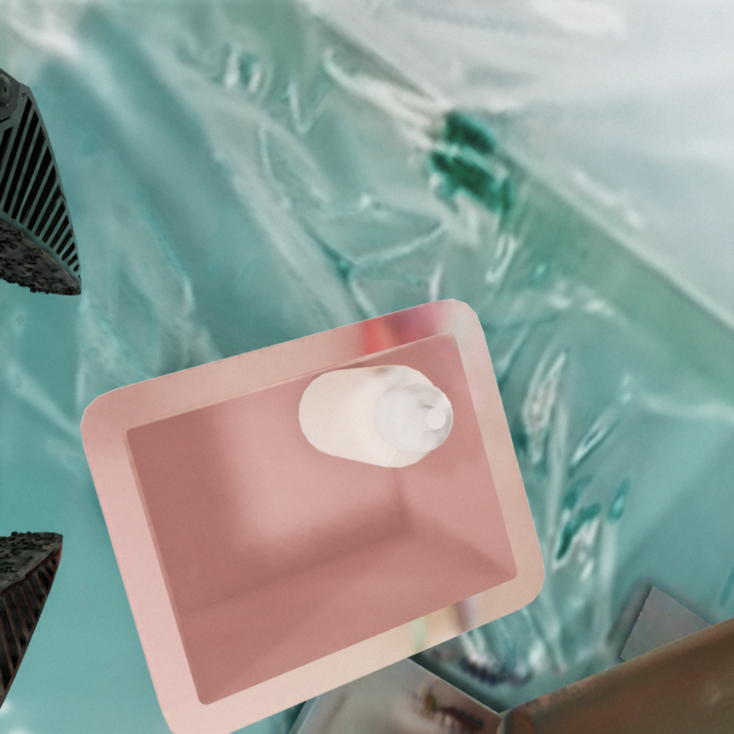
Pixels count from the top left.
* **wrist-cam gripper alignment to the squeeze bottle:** 3.0 inches to the right; 0.1 inches up.
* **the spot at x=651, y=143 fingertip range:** 13.1 inches.
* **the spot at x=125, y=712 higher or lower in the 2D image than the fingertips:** Lower.
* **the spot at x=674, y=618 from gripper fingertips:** 13.0 inches.
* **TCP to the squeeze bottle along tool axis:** 3.2 inches.
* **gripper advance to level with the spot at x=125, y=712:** 5.4 inches.
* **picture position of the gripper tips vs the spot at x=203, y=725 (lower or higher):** Higher.
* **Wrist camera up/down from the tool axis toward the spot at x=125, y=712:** Down.
